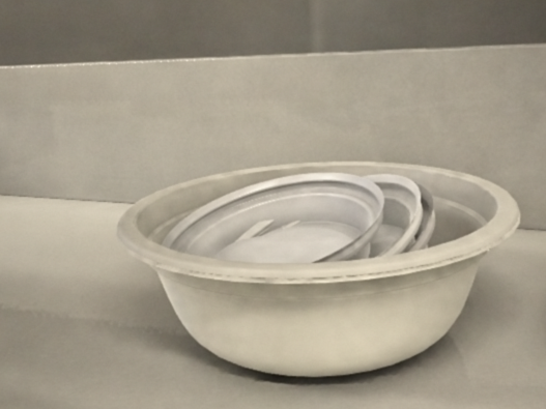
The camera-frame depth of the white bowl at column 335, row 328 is 8.3in.
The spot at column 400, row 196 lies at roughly 10.9in from the camera.
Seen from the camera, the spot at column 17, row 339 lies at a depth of 11.2in.
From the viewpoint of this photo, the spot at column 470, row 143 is 15.1in away.
